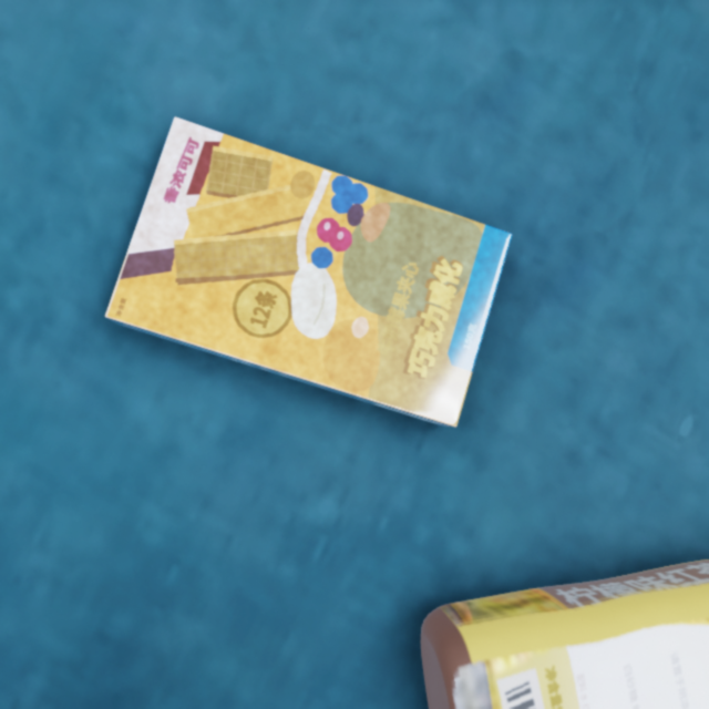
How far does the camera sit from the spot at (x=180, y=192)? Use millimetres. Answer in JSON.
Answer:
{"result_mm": 295}
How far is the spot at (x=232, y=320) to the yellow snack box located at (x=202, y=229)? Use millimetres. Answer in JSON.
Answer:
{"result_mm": 39}
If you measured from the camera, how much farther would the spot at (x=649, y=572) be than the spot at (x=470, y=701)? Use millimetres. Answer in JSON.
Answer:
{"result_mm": 57}
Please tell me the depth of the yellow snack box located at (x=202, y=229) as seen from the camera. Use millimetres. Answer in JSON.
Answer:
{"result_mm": 295}
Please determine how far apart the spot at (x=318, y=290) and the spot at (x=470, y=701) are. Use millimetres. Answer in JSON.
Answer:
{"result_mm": 167}
